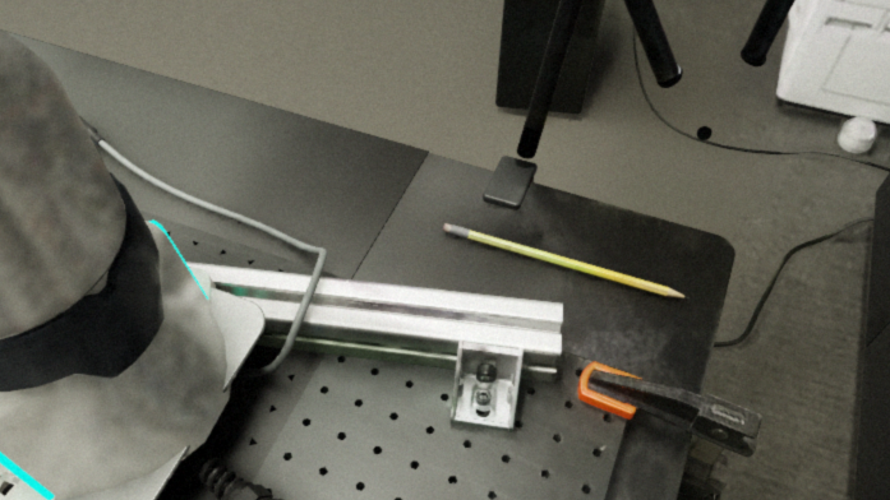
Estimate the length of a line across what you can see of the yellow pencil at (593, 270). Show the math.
True size ≈ 19.0 cm
Edges: (443, 227), (689, 298)
Size in pixels = √((689 - 443)² + (298 - 227)²) = 256 px
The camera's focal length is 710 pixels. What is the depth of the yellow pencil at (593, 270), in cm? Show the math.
Depth = focal length · true size / size in pixels = 710 · 19.0 / 256 = 52.7 cm
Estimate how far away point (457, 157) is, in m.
1.720
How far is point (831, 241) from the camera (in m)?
1.525
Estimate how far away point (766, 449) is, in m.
1.264
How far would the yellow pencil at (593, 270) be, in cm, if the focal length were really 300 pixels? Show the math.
Depth = focal length · true size / size in pixels = 300 · 19.0 / 256 = 22.3 cm
